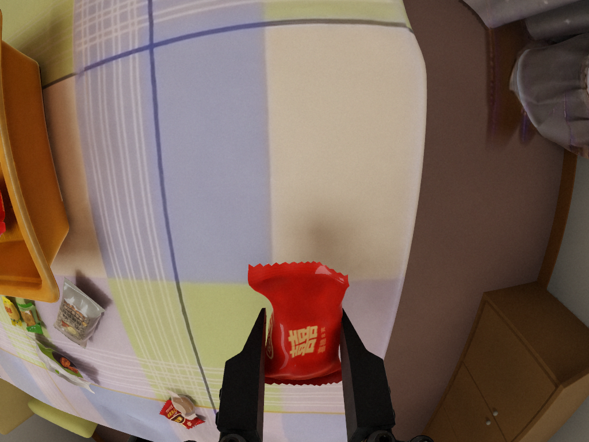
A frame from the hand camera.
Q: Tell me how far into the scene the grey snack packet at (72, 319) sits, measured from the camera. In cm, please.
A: 18.8 centimeters
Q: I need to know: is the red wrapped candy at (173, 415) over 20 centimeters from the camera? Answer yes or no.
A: Yes
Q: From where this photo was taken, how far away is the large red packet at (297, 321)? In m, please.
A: 0.103 meters
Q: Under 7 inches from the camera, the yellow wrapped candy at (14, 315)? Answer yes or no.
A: No
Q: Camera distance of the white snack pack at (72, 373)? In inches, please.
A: 8.6 inches
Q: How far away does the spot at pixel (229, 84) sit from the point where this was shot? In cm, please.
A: 14.9 centimeters
